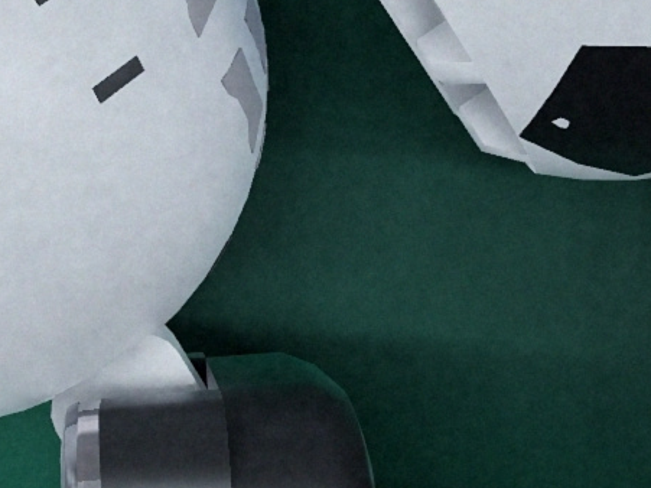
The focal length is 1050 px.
Input: Depth of the point at column 479, row 109 from the viewer? Answer in inches.
Output: The point at column 479, row 109 sits about 3.5 in away.
Input: Say the depth of the point at column 324, row 214. Answer in inches.
Output: About 5.1 in from the camera.
Input: Depth reading at the point at column 491, row 337? Answer in inches.
Output: Approximately 5.0 in.
Input: Between the point at column 377, row 295 and the point at column 15, row 10, which is nearer the lens?
Output: The point at column 15, row 10 is nearer.
Input: Say the depth of the point at column 487, row 263. Answer in inches.
Output: 5.0 in from the camera.
Input: Please tell me the depth of the point at column 565, row 236 as seen from the camera. Answer in inches.
Output: Somewhere near 4.9 in.
